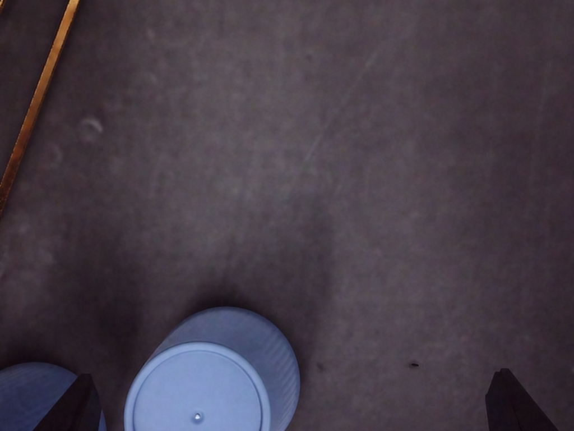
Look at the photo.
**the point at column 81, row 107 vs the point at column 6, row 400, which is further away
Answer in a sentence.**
Between the point at column 81, row 107 and the point at column 6, row 400, the more distant from the lens is the point at column 81, row 107.

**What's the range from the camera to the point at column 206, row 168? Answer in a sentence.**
The camera is separated from the point at column 206, row 168 by 353 millimeters.

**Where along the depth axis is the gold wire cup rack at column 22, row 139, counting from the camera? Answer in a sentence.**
Measured from the camera, the gold wire cup rack at column 22, row 139 is 352 millimeters away.

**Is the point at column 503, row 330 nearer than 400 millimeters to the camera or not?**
Yes.

